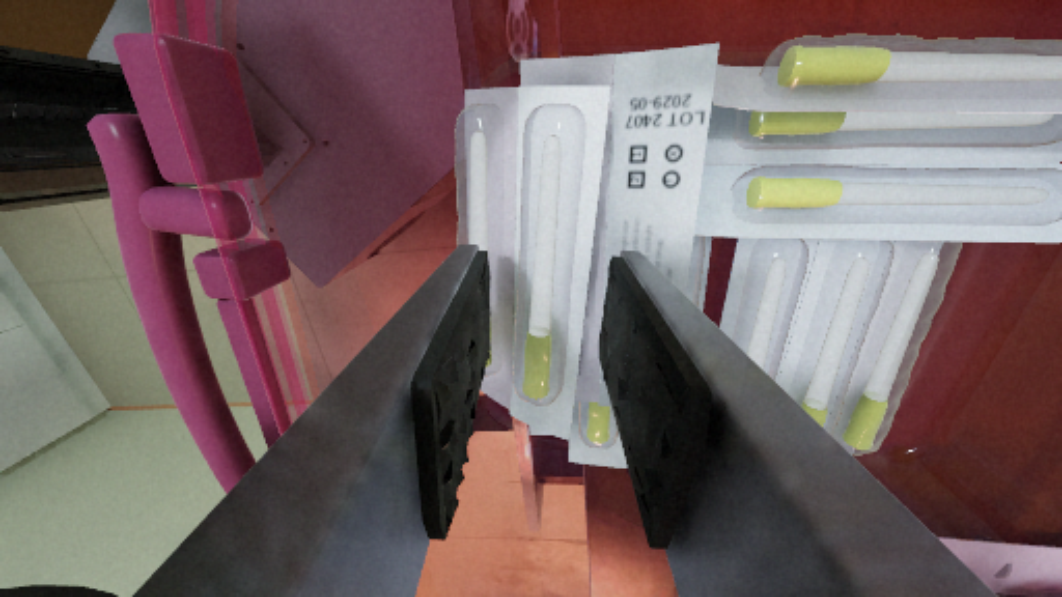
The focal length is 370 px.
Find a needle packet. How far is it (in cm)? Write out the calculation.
Location: (847, 63)
Opposite edges: (886, 111), (887, 35)
Size in the image = sqrt((887 - 886)^2 + (111 - 35)^2) = 76 px
Physical size ≈ 1.4 cm
Depth = focal length * physical size / size in the image = 370 * 1.4 / 76 = 6.8 cm
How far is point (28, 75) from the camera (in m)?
0.399
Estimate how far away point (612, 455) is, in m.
0.119
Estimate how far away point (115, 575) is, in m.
0.839
